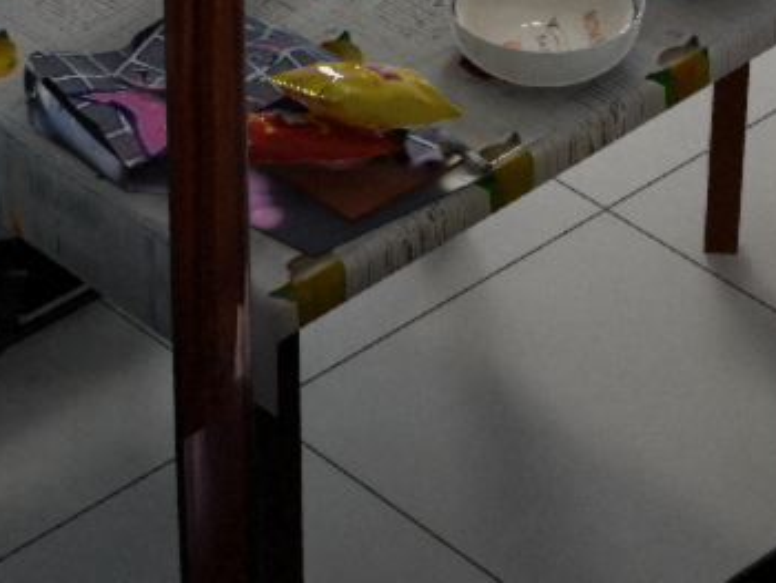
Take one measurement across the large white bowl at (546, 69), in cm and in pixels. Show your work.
Actual size ≈ 19.8 cm
Opposite edges: (448, 15), (642, 15)
Size in the image = 642 − 448 = 194 px
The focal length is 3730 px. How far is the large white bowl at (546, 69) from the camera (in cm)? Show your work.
Depth = focal length × actual size ÷ size in the image = 3730 × 19.8 ÷ 194 = 380.7 cm
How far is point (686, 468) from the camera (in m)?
4.382
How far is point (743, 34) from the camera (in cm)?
382.3
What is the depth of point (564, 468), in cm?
439.1
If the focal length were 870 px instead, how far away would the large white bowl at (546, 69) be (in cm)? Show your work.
Depth = focal length × actual size ÷ size in the image = 870 × 19.8 ÷ 194 = 88.8 cm
